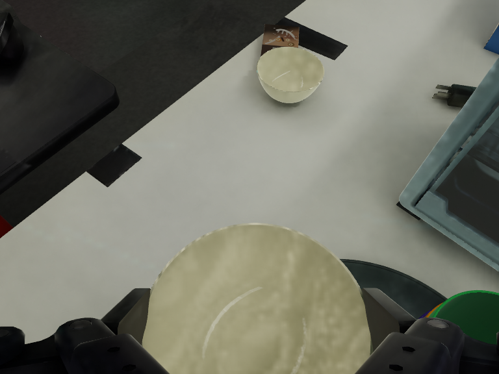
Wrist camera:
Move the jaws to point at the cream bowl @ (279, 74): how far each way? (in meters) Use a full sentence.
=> Lining the jaws up with the cream bowl @ (279, 74) requires a translation of 0.037 m to the right and 0.189 m up.
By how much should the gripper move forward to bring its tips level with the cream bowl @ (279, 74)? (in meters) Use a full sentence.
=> The fingertips would come level with the cream bowl @ (279, 74) after a forward move of 0.342 m.
